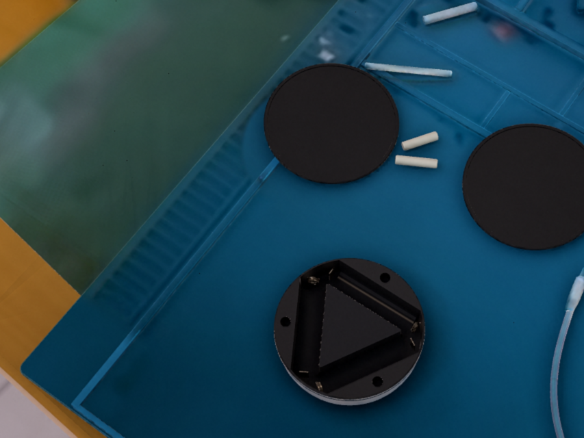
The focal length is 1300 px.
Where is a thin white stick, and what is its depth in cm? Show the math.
Pixel: (409, 69)
Endpoints: (364, 65), (451, 73)
Apparent size = √((451 - 364)² + (73 - 65)²) = 87 px
Actual size ≈ 4.4 cm
Distance from the camera = focal length · actual size / apparent size = 1300 · 4.4 / 87 = 65.7 cm
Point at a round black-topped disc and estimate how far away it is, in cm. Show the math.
Pixel: (375, 334)
Endpoints: (274, 331), (424, 331)
Apparent size = 424 - 274 = 150 px
Actual size ≈ 6.7 cm
Distance from the camera = focal length · actual size / apparent size = 1300 · 6.7 / 150 = 58.1 cm
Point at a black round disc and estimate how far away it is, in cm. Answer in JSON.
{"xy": [539, 187], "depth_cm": 61.9}
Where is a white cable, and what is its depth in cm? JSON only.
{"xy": [578, 292], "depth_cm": 59.3}
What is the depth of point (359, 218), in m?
0.620
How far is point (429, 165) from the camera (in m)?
0.626
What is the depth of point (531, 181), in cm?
62.0
